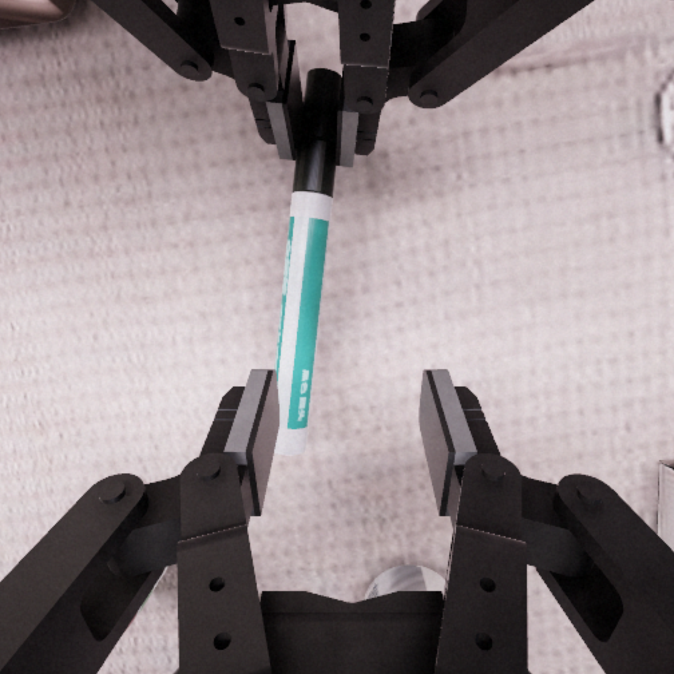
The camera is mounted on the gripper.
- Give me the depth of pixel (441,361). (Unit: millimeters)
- 228 millimetres
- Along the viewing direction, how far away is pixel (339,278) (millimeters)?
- 226 millimetres
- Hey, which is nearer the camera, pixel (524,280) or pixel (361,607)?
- pixel (361,607)
